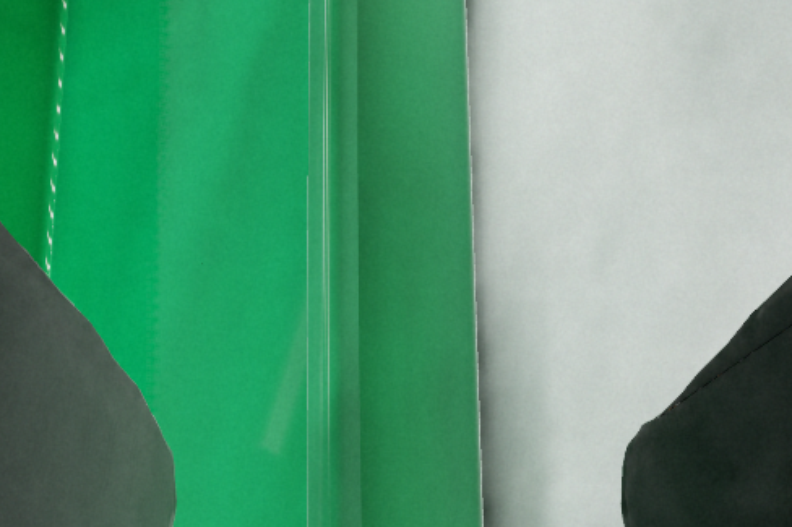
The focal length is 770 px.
- Teleop check: in the wrist view, should I jog up or down to line up with pixel 682,36, and how far in mm? Reply in plain English.
- That's 59 millimeters up, gripper frame.
- Gripper pointing at pixel 448,357 with under 10 millimeters of offset from its axis? Answer yes or no.
- No.
- In the image from the wrist camera, what shift lines the gripper up on pixel 734,55 in mm? Reply in plain English.
- Shift it 73 millimeters right and 54 millimeters up.
- How far to the side of the end effector does pixel 682,36 lie in mm? Reply in plain English.
- It's 65 millimeters right.
- How far is pixel 734,55 from me, looking through this camera in mm? Reply in plain English.
- It's 164 millimeters away.
